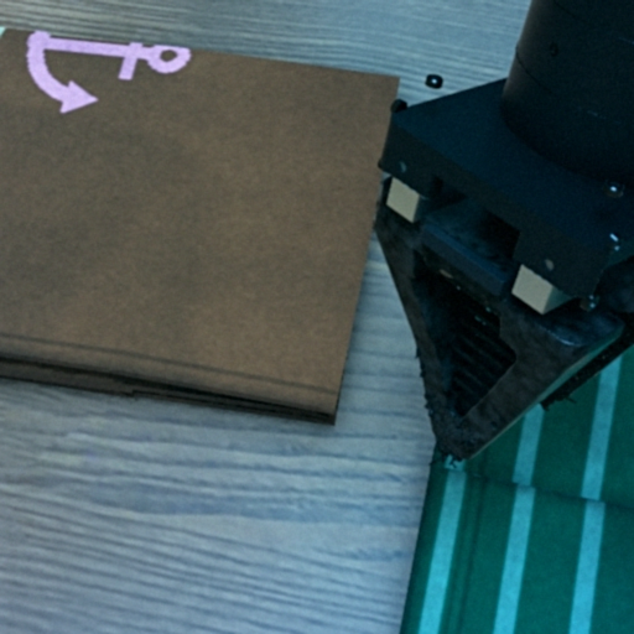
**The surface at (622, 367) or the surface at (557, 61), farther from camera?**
The surface at (622, 367)

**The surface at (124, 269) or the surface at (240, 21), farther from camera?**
The surface at (240, 21)

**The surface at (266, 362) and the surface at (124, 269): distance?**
7.1 centimetres

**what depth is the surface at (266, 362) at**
40.0 centimetres

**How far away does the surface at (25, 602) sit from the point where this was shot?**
38.5 centimetres

